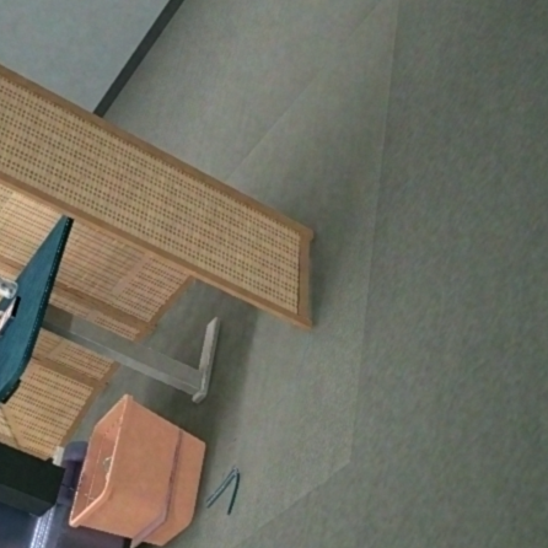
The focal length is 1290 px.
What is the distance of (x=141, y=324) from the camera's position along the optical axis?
18.507 ft

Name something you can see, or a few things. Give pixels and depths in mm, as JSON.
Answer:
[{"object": "orange tub", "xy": [154, 508], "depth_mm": 4192}, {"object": "white bottle", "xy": [6, 291], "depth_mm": 4794}]

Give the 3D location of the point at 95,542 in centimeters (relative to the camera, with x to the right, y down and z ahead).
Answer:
(-60.7, 91.1, 435.5)

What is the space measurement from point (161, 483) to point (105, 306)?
1.482 m

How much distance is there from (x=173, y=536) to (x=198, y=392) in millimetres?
568

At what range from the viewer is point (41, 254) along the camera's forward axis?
4668 millimetres

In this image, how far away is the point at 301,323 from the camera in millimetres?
4035

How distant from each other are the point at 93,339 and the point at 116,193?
2.433 ft

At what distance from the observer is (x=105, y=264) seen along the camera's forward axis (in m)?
5.377

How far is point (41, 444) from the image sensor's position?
239.08 inches

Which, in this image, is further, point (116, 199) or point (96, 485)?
point (96, 485)

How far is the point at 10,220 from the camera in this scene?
5.241m

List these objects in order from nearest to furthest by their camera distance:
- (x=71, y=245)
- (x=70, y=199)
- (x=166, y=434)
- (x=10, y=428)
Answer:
1. (x=70, y=199)
2. (x=166, y=434)
3. (x=71, y=245)
4. (x=10, y=428)

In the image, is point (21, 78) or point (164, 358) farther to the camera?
point (164, 358)

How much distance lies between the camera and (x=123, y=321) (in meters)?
5.634

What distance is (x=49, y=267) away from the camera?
4.403m

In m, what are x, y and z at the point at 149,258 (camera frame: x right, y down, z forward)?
(-0.514, -0.063, 5.316)

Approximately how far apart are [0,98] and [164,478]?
133.7cm
